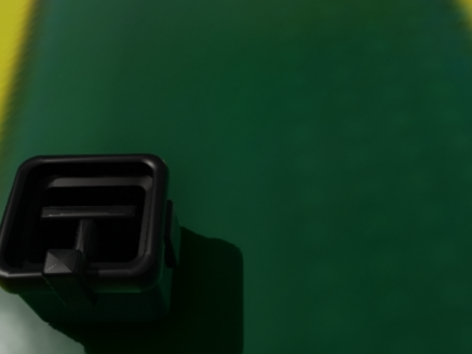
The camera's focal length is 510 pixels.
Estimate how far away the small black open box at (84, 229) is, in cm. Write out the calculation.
Actual size ≈ 3.4 cm
Edges: (84, 154), (84, 322)
Size in pixels = 322 − 154 = 168 px
Depth = focal length × actual size / size in pixels = 510 × 3.4 / 168 = 10.3 cm
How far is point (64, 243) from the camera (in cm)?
10.5
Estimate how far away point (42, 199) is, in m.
0.102
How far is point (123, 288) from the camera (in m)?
0.090
